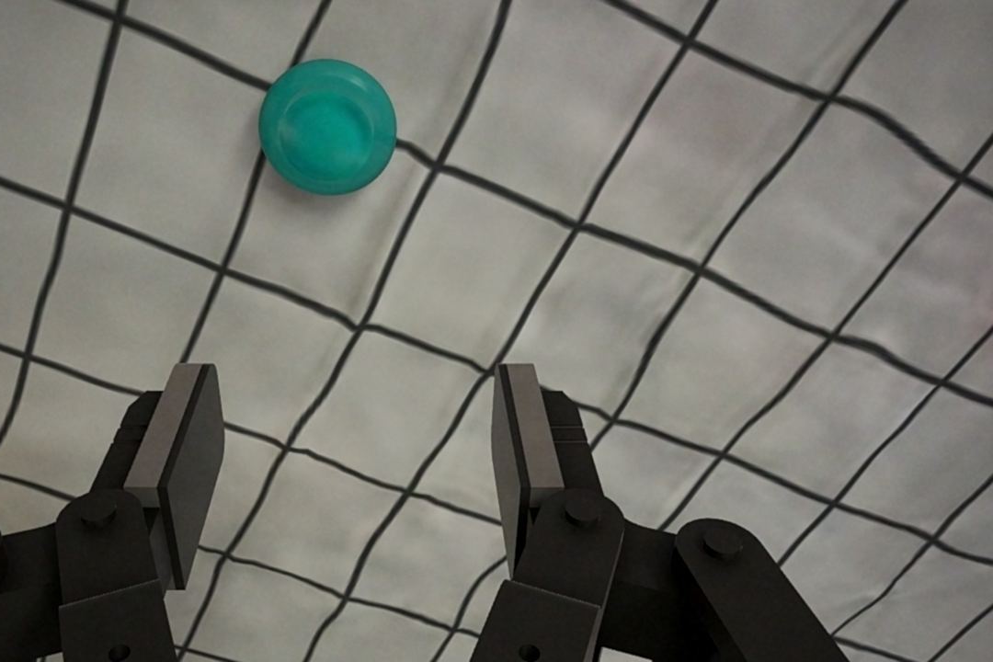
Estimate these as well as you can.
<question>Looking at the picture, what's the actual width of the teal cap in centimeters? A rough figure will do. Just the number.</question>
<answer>3</answer>
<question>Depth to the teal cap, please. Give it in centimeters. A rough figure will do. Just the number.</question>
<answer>20</answer>
